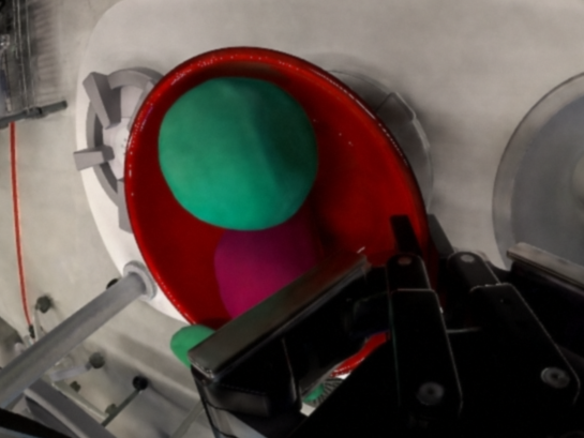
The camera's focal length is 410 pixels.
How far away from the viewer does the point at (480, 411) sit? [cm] 6.8
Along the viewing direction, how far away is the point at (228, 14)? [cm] 25.1
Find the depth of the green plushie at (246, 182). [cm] 15.2
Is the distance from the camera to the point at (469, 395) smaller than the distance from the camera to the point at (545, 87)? Yes.
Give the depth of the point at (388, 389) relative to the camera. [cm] 7.8
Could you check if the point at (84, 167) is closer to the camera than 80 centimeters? Yes.
